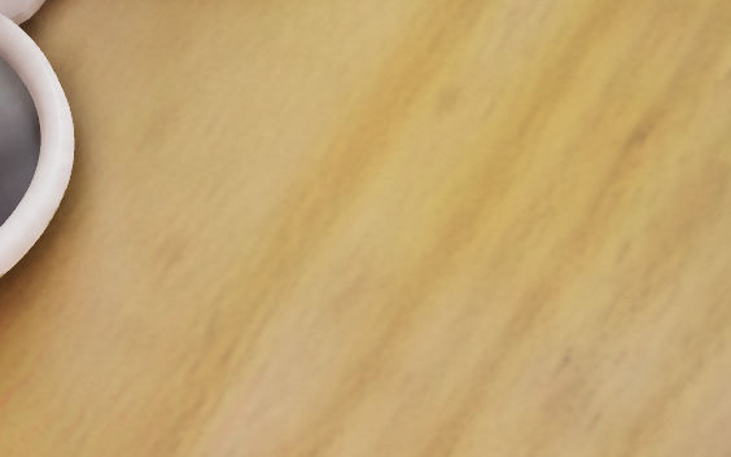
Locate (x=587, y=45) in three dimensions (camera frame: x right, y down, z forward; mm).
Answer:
(24, -19, 510)

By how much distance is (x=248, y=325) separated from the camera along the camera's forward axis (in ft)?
1.659

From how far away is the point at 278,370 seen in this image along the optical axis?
0.501 meters

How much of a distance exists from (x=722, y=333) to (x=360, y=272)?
42 millimetres

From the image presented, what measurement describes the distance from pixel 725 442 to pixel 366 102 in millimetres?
64

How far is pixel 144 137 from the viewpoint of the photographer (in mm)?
525

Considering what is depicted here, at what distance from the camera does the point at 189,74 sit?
528 millimetres

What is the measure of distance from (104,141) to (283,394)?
0.143 ft

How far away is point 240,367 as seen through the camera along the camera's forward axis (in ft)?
1.650

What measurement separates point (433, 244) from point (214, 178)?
29 millimetres

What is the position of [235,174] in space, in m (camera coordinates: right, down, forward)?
(-0.014, -0.006, 0.517)

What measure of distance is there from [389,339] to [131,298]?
0.032 metres

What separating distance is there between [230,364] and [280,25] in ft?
0.143

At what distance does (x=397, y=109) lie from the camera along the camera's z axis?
514 mm

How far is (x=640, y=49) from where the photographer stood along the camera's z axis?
50.7 cm

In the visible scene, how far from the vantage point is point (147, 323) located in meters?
0.511

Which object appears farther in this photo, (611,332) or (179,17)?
(179,17)

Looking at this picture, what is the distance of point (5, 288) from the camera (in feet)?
1.707

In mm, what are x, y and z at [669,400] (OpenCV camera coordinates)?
(30, 17, 481)

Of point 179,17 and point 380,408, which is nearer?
point 380,408
